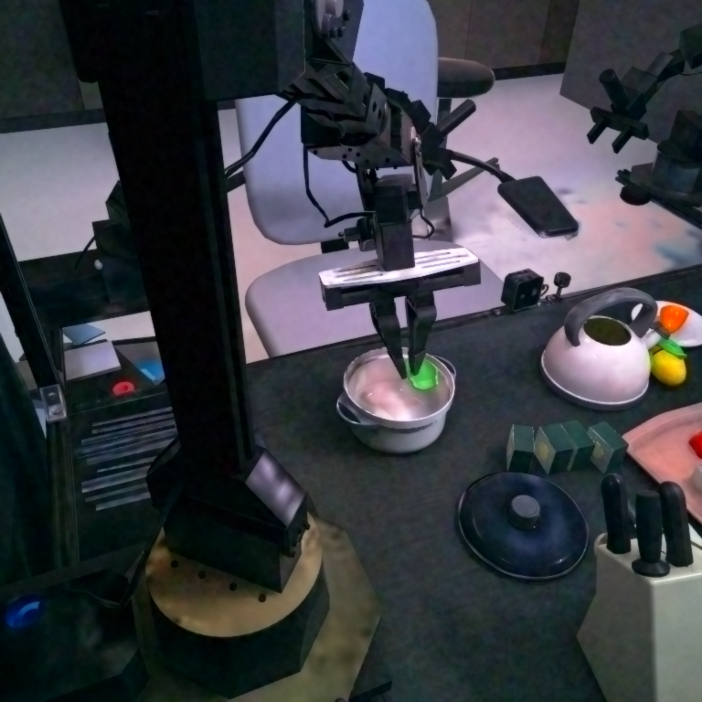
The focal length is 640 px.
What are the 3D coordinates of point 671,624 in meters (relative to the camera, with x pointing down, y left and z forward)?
(0.178, -0.209, 0.415)

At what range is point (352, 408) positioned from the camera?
2.137 feet

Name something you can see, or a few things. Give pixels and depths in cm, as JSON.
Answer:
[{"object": "toy sharpening steel", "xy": [643, 514], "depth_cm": 41.6}, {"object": "pale toy kettle", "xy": [589, 366], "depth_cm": 71.1}, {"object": "dark blue pot lid", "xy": [544, 530], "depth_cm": 58.5}, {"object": "toy kitchen knife", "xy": [679, 527], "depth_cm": 42.2}]

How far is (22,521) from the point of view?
2.224ft

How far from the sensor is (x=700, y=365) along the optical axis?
31.42 inches

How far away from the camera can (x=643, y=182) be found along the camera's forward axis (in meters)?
1.16

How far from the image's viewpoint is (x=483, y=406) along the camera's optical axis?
732 millimetres

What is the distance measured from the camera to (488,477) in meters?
0.64

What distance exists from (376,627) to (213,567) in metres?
0.14

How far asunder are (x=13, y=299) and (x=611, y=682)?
1.996ft

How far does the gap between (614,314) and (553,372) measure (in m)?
0.20

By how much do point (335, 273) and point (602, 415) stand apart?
0.35 metres

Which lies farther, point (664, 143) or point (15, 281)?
point (664, 143)

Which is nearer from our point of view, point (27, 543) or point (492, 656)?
point (492, 656)

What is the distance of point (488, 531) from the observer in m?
0.58

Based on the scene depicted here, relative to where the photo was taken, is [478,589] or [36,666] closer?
[36,666]

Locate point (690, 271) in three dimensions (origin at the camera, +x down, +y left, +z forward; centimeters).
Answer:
(-12.1, -51.8, 97.2)

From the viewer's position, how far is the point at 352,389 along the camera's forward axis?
0.71 meters
